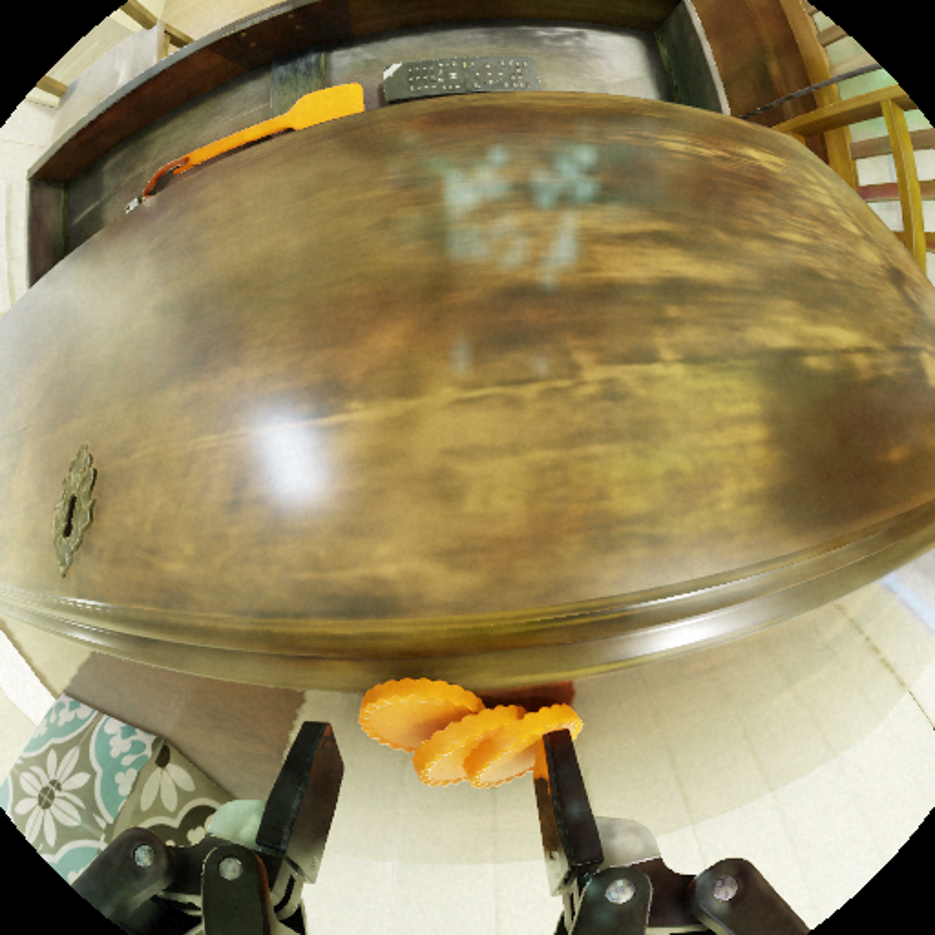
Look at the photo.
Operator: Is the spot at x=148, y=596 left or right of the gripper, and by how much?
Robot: Left by 3.4 inches
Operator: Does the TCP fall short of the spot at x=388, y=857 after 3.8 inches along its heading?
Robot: No
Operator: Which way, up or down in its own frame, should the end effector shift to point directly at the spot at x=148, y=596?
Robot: Up
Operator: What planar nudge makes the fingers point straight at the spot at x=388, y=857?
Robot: Left by 2.0 inches, down by 9.1 inches
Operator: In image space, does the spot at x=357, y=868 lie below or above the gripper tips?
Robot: Below
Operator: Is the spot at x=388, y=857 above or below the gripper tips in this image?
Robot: Below
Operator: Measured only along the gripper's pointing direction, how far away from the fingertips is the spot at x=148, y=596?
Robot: 0.5 inches
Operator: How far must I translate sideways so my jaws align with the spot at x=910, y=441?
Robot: Right by 6.8 inches
